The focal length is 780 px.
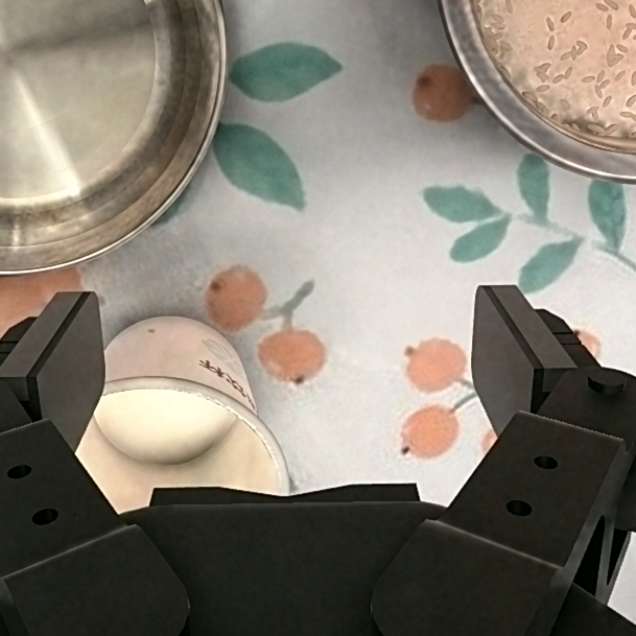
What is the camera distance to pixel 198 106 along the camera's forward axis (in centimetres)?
24.1

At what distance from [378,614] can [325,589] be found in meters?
0.015

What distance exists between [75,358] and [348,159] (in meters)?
0.148

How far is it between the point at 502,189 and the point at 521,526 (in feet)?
0.690

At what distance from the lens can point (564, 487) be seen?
3.25 inches

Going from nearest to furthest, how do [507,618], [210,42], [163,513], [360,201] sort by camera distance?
1. [507,618]
2. [163,513]
3. [210,42]
4. [360,201]

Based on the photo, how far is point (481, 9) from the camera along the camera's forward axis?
225 millimetres

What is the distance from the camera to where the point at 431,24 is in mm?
252

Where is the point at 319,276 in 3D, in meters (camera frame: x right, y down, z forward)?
(0.000, -0.015, 0.272)

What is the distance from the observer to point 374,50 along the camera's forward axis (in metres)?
0.252

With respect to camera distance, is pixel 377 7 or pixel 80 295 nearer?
pixel 80 295

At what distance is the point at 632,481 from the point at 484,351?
1.72 inches

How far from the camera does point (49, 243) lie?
9.80 inches

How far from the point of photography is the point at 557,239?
0.918ft

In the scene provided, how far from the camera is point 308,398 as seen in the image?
28.4 centimetres

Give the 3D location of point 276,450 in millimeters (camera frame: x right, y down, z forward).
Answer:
(-10, 33, 199)

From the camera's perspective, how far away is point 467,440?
0.298 meters

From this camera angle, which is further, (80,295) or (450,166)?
(450,166)

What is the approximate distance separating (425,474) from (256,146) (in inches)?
5.41

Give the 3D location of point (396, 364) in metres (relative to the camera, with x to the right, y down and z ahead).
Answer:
(0.028, 0.016, 0.285)

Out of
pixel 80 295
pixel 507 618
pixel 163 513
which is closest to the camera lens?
pixel 507 618

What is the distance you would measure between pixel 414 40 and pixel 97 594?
0.225 meters

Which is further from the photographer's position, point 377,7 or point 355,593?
point 377,7
